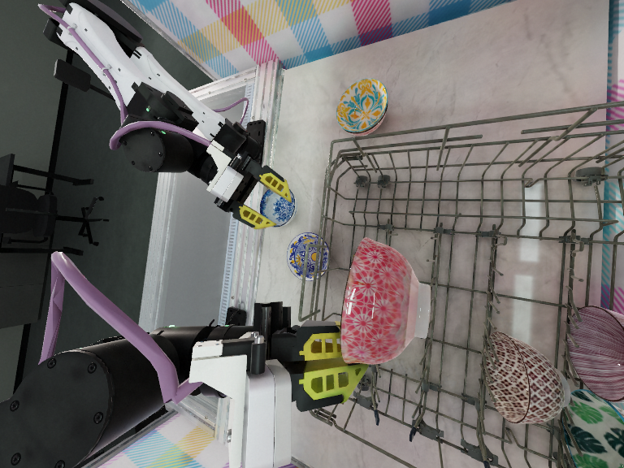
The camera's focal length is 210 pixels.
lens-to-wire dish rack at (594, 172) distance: 34.2 cm
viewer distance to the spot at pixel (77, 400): 11.2 cm
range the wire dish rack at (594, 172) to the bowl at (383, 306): 47.0 cm
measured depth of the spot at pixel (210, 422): 69.5 cm
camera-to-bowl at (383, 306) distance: 15.4 cm
